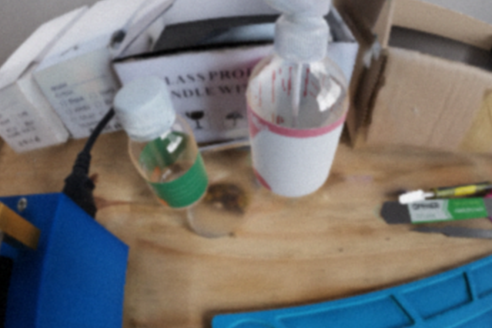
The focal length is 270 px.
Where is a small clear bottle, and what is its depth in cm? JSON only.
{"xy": [181, 161], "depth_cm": 15.6}
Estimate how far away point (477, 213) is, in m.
0.19
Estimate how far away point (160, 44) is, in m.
0.21
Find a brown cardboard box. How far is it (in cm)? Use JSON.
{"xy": [390, 84], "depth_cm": 17.4}
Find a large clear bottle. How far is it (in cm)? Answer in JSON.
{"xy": [285, 124], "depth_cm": 13.6}
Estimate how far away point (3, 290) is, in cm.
7.4
